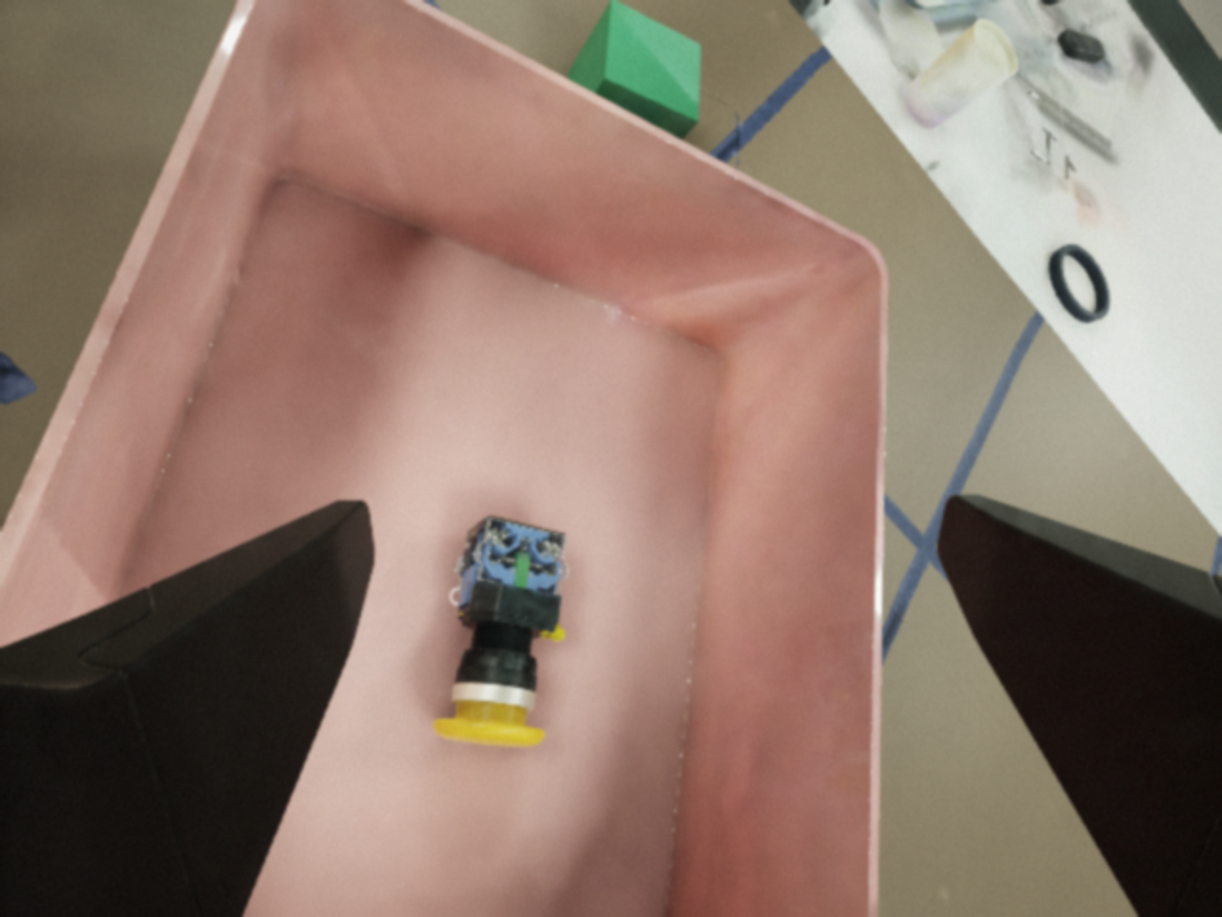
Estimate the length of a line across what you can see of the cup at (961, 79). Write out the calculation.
Actual span ≈ 4.9 cm
Edges: (939, 55), (978, 97)
Span in the image = √((978 − 939)² + (97 − 55)²) = 57 px
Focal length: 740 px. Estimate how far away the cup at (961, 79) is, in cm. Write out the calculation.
Depth = focal length × actual span / span in the image = 740 × 4.9 / 57 = 63.6 cm
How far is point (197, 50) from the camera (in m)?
0.300
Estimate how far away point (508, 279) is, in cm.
33.3
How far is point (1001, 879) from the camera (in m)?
0.385
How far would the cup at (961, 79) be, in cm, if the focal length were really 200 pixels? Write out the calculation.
Depth = focal length × actual span / span in the image = 200 × 4.9 / 57 = 17.2 cm
